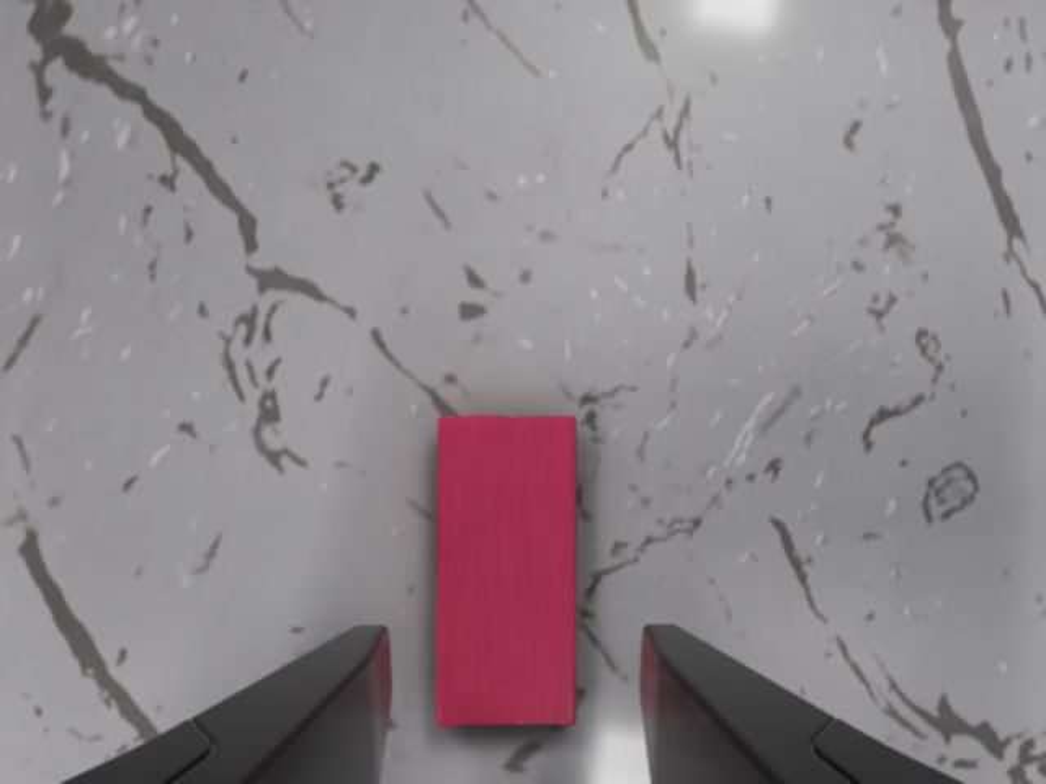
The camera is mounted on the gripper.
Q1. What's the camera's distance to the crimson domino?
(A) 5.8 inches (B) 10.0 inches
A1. (A) 5.8 inches

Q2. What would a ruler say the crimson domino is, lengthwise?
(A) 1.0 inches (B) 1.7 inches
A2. (B) 1.7 inches

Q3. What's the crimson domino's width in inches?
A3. 0.8 inches

